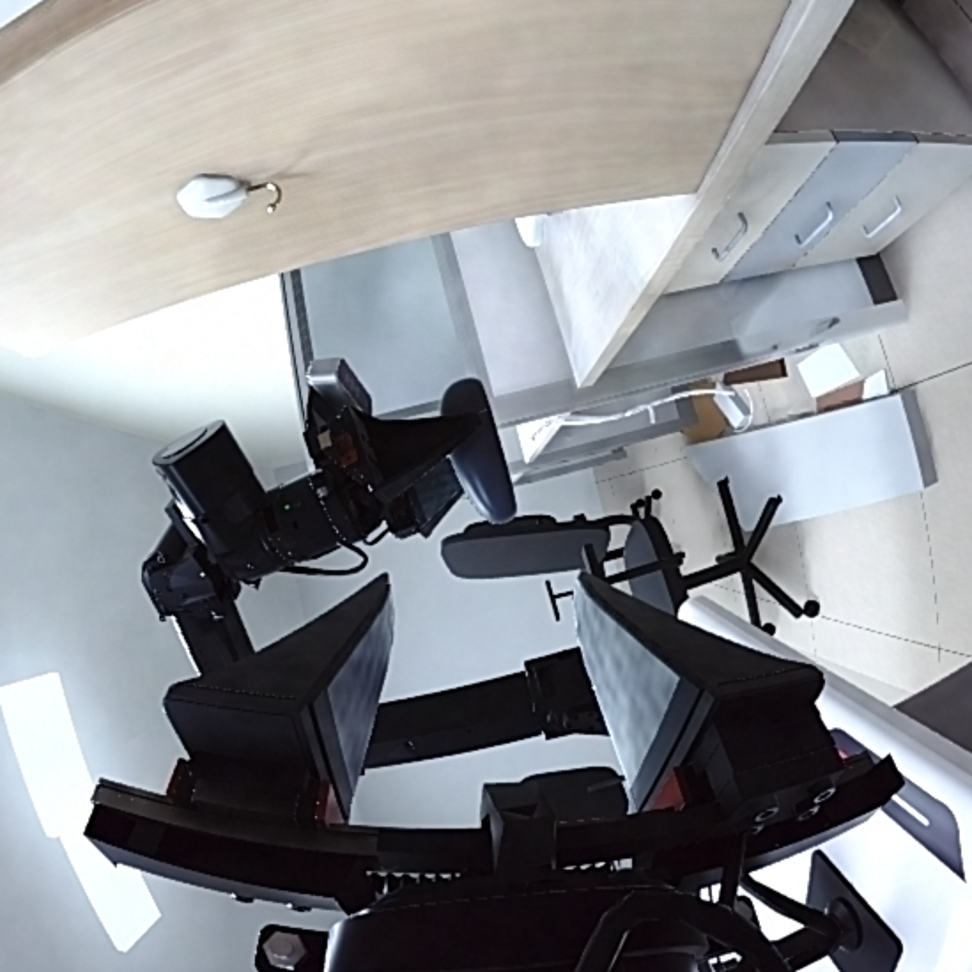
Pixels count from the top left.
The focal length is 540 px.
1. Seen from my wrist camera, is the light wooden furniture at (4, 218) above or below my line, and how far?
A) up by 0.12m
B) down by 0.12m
A) up by 0.12m
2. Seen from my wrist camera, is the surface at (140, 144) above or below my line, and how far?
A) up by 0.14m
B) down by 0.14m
A) up by 0.14m
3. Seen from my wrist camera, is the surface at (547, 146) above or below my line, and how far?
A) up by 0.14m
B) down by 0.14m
A) up by 0.14m
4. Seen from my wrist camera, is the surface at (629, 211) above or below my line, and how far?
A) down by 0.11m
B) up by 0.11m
B) up by 0.11m
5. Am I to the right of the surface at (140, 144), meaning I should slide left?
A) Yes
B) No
A) Yes
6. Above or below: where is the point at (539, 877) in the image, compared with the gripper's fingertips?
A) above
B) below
B) below
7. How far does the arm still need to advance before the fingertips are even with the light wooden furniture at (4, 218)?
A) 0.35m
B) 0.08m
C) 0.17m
B) 0.08m
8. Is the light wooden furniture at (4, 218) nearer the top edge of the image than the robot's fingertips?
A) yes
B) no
A) yes
